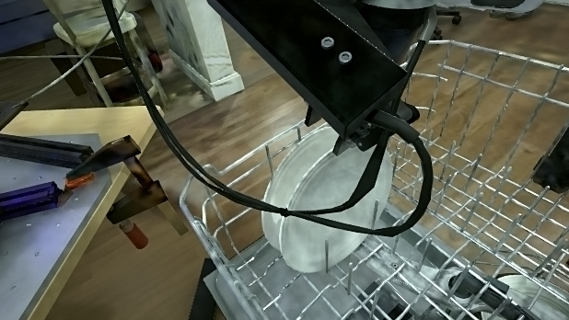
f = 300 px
* **the dishwasher rack at (548, 173) distance to camera:** 48.2 centimeters
* **the surface at (101, 134) depth:** 50.3 centimeters
* **the surface at (293, 32)/the surface at (214, 68) closer to camera:** The surface at (293, 32)
